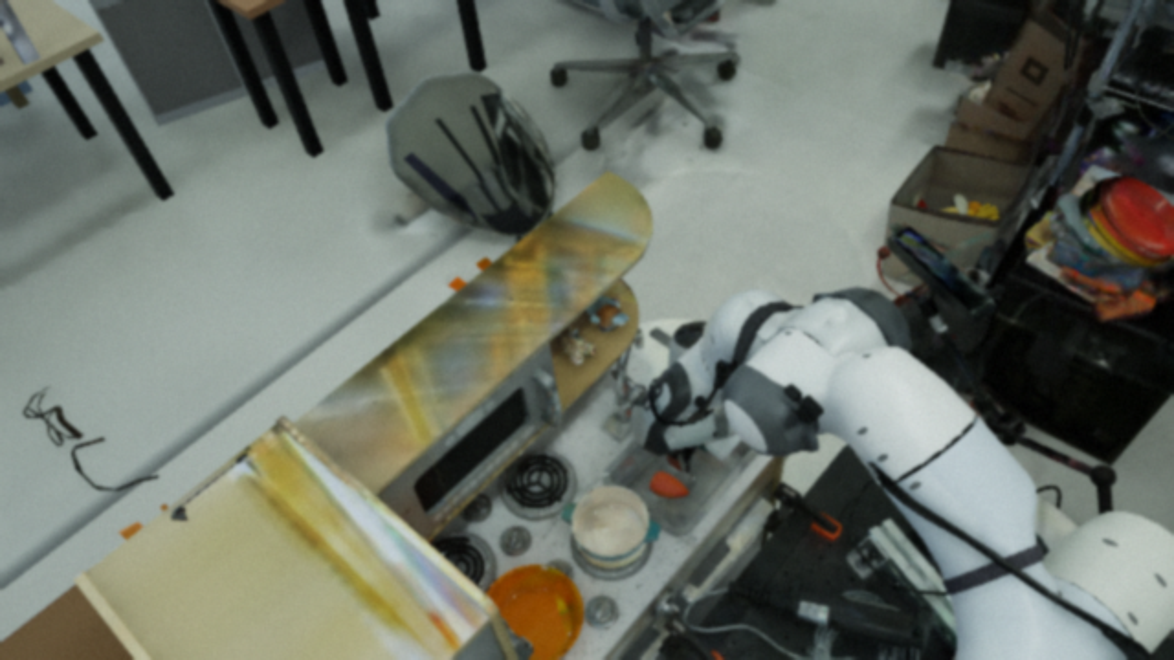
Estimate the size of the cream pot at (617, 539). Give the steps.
True size ≈ 13.0 cm
Opposite edges: (592, 489), (632, 560)
Size in pixels = √((632 - 592)² + (560 - 489)²) = 81 px
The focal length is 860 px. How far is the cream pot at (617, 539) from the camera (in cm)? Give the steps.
Distance = focal length × true size / size in pixels = 860 × 13.0 / 81 = 138.0 cm
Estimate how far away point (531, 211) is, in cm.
268.8
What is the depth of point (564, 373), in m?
1.343
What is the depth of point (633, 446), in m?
1.532
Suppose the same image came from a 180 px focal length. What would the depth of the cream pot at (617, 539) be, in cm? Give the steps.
Distance = focal length × true size / size in pixels = 180 × 13.0 / 81 = 28.9 cm
